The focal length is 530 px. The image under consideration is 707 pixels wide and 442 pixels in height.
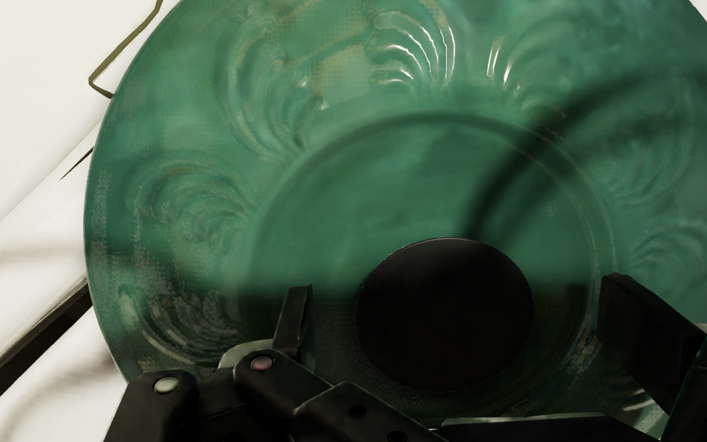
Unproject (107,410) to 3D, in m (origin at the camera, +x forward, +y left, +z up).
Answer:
(0.218, 0.101, -0.078)

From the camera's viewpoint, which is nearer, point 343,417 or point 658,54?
point 343,417

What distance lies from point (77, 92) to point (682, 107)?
188 millimetres

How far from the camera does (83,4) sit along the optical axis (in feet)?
0.516

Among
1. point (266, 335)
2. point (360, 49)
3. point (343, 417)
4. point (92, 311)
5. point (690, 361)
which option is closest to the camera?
point (343, 417)

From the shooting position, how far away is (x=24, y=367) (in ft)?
2.916

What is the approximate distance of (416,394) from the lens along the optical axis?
0.190 m

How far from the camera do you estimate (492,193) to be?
0.546ft

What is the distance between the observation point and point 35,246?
190mm

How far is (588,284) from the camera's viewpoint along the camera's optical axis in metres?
0.176

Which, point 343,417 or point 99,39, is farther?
point 99,39

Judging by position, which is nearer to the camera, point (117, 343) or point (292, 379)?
point (292, 379)

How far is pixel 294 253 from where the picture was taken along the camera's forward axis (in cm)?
17.3

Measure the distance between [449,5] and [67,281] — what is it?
6.50 inches

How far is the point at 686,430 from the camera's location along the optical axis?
81 millimetres

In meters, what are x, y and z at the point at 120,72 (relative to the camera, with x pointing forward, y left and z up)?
(0.167, 0.074, 0.047)

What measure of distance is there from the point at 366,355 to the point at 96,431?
5.27 inches

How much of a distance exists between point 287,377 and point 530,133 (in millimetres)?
100

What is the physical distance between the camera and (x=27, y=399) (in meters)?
0.219

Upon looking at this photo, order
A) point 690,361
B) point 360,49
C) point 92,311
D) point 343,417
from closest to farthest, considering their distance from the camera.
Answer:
point 343,417 < point 690,361 < point 360,49 < point 92,311

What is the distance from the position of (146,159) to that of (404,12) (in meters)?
0.091

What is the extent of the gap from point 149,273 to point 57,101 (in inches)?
2.43

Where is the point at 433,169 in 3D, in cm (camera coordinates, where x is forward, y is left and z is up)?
(16.4, -2.5, 1.6)
